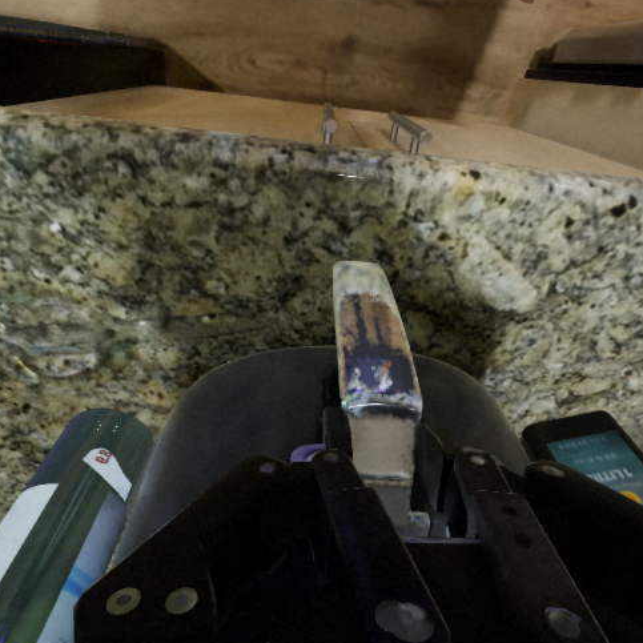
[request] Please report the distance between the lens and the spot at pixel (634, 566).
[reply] 9.8 cm.
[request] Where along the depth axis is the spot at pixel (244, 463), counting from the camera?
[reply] 11.5 cm.
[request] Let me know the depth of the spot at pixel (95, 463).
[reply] 30.5 cm.
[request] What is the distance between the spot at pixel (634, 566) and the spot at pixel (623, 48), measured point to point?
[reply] 89.1 cm.
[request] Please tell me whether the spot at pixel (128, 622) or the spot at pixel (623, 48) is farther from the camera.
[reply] The spot at pixel (623, 48).
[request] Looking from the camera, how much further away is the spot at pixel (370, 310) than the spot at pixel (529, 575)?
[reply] 12.2 cm.
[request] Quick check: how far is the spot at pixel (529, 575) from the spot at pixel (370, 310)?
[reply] 13.2 cm.
